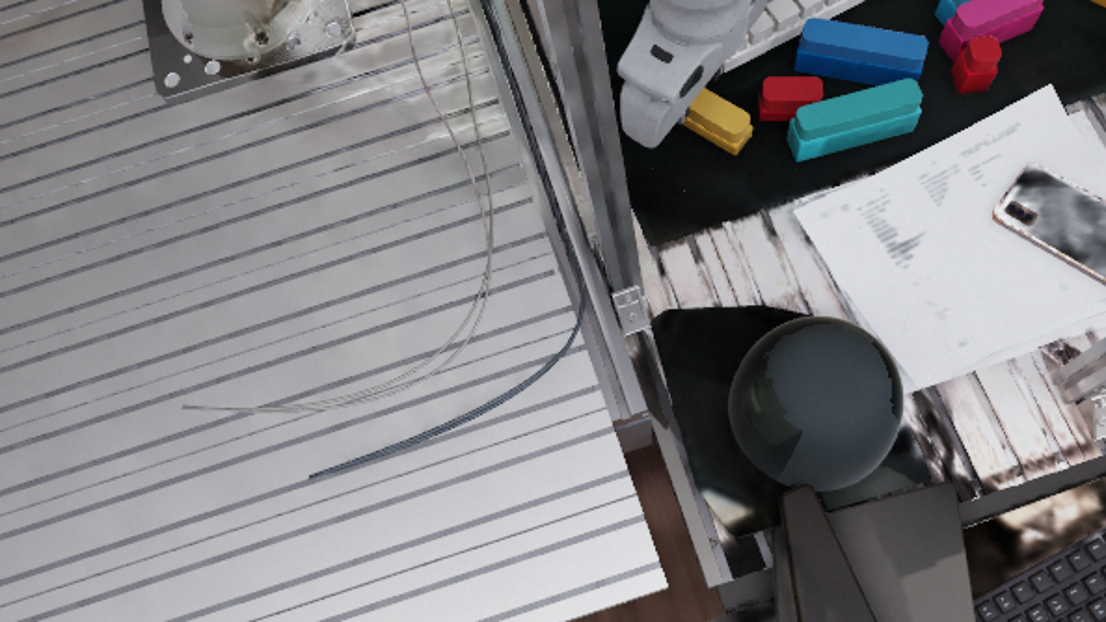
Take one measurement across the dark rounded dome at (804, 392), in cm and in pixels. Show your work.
Physical span ~ 21.1 cm
Edge pixels: (679, 430), (897, 365)
Span in pixels = sqrt((897 - 679)**2 + (430 - 365)**2) = 227 px
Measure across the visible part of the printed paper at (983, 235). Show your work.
Physical span ~ 21.2 cm
Edge pixels: (937, 143), (1032, 333)
Span in pixels = sqrt((1032 - 937)**2 + (333 - 143)**2) = 212 px
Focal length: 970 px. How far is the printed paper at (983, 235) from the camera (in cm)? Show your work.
Depth = focal length * physical span / span in pixels = 970 * 21.2 / 212 = 97.0 cm
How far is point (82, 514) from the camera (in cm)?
87.1
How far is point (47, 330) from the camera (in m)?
0.945
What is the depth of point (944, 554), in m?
0.843
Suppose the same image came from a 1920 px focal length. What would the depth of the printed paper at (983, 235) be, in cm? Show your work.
Depth = focal length * physical span / span in pixels = 1920 * 21.2 / 212 = 192.0 cm
